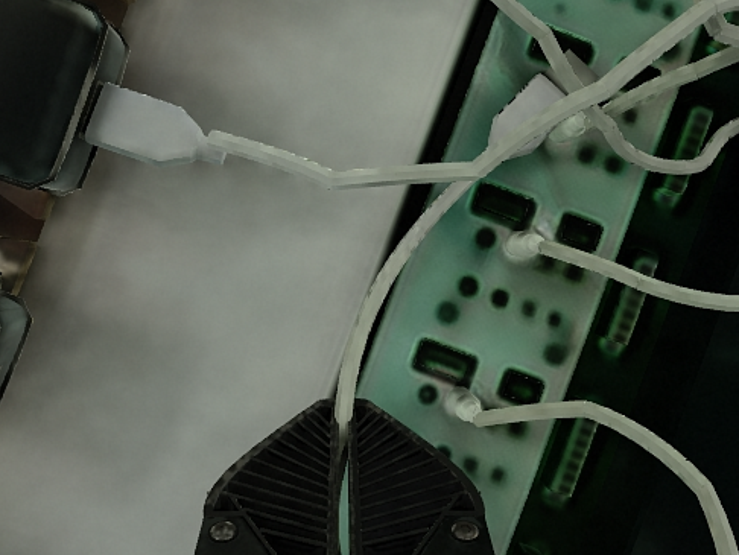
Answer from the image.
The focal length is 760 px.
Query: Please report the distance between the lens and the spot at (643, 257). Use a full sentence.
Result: From the viewpoint of this photo, the spot at (643, 257) is 24.1 centimeters away.
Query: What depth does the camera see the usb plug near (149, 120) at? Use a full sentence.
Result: The z-distance from the camera to the usb plug near (149, 120) is 17.2 centimeters.
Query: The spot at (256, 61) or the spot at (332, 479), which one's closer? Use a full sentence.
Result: Of the spot at (332, 479) and the spot at (256, 61), the camera is closer to the spot at (332, 479).
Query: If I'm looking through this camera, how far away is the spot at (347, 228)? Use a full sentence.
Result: The spot at (347, 228) is at a depth of 22.3 centimeters.
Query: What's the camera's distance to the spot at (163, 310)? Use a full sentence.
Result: The spot at (163, 310) is at a depth of 22.0 centimeters.
